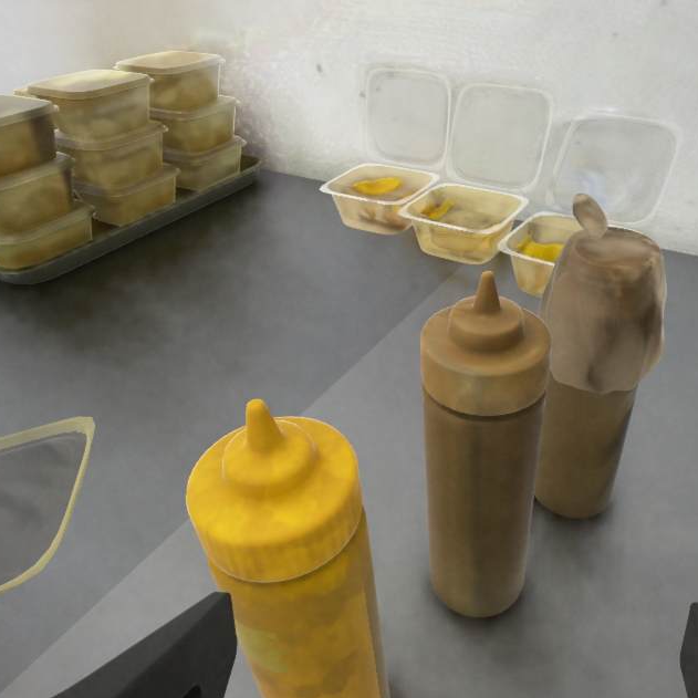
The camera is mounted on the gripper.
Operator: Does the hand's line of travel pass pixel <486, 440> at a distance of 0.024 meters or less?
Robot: no
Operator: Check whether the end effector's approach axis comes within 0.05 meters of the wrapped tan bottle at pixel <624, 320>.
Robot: no
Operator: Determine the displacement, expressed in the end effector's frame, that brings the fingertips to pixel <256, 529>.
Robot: left 0.060 meters; down 0.029 meters; forward 0.061 meters
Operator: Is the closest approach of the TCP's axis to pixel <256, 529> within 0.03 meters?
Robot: no
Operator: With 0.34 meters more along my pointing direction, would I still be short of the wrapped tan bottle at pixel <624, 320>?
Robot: no
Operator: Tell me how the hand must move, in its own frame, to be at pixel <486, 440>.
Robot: right 0.011 meters; down 0.042 meters; forward 0.143 meters
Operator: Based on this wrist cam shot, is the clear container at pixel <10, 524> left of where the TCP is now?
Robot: yes
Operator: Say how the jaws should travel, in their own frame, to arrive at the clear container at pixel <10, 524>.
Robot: left 0.246 meters; down 0.121 meters; forward 0.175 meters
